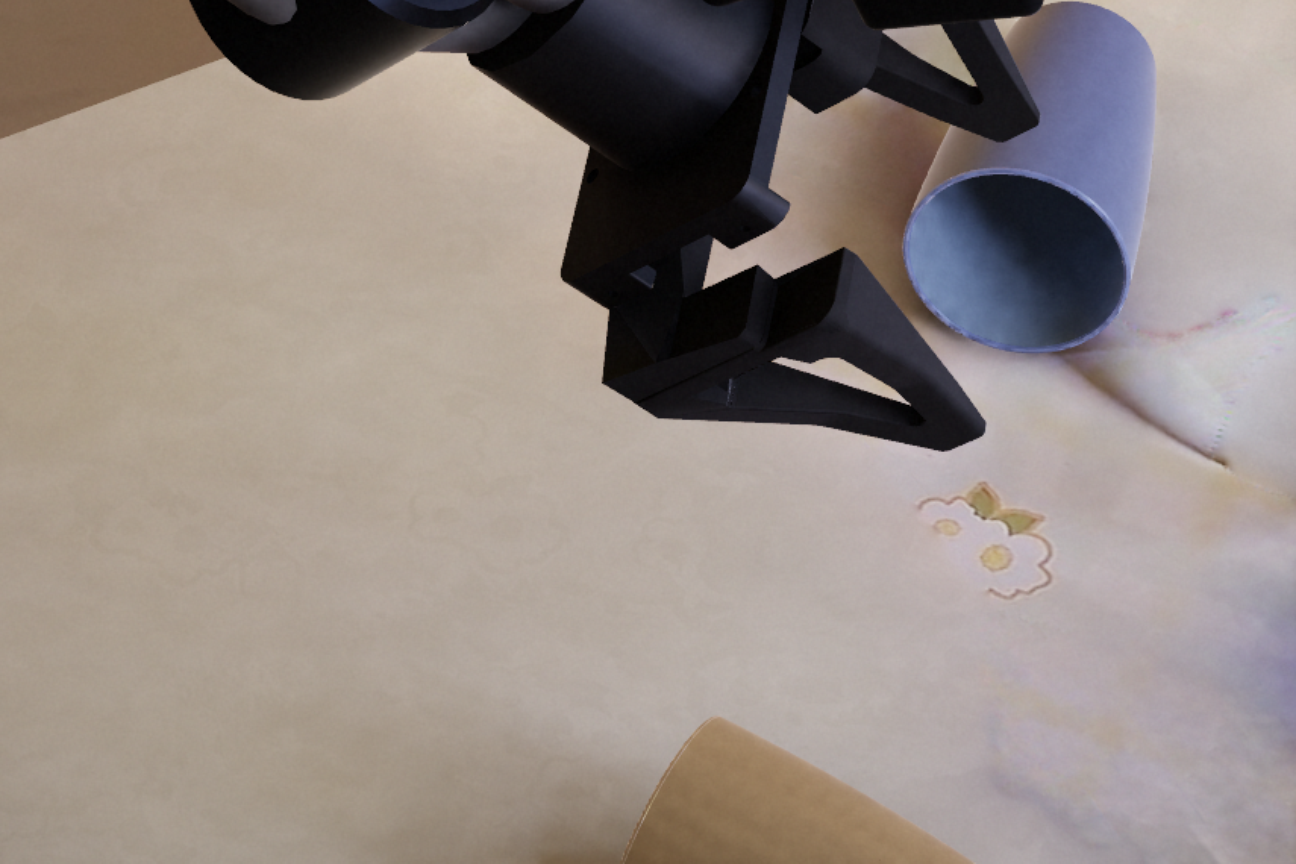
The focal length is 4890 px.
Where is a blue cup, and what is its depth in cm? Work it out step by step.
Pixel: (1051, 199)
Edges: (982, 343), (1118, 13)
Size in the image = sqrt((1118 - 982)**2 + (343 - 13)**2) = 357 px
Real size ~ 11.8 cm
Distance = focal length * real size / size in the image = 4890 * 11.8 / 357 = 161.6 cm
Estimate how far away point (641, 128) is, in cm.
110.9
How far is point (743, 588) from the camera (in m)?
1.441
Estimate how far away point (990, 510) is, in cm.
146.4
